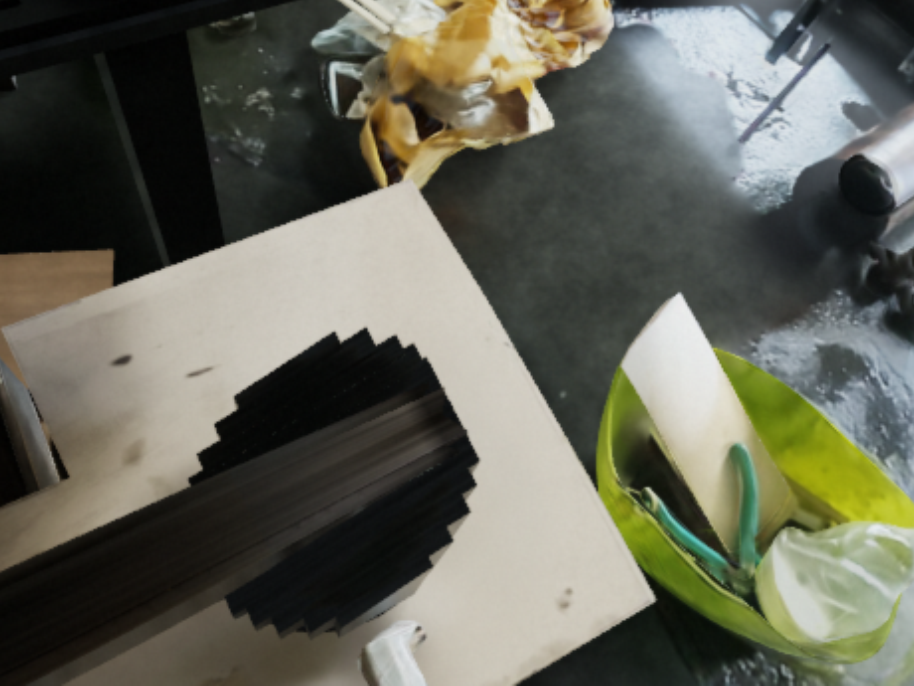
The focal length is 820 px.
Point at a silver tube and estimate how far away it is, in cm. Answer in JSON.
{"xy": [897, 179], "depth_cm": 99.0}
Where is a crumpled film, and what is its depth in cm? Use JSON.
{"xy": [362, 50], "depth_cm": 96.5}
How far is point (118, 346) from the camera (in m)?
0.33
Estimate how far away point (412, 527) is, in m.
0.27
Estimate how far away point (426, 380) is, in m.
0.28
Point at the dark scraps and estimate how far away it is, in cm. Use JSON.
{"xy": [907, 327], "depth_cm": 96.0}
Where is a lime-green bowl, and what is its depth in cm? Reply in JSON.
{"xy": [720, 517], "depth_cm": 75.9}
